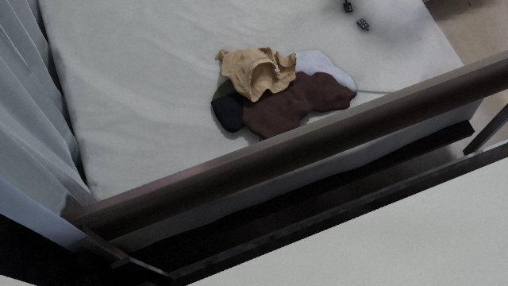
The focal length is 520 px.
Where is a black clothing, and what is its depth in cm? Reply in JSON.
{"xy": [232, 109], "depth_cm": 185.9}
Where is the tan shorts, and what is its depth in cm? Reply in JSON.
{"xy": [243, 67], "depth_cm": 183.1}
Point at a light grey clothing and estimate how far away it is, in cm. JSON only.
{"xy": [308, 64], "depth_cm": 193.9}
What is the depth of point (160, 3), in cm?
210.8
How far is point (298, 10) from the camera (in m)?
2.08
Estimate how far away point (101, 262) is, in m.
1.57
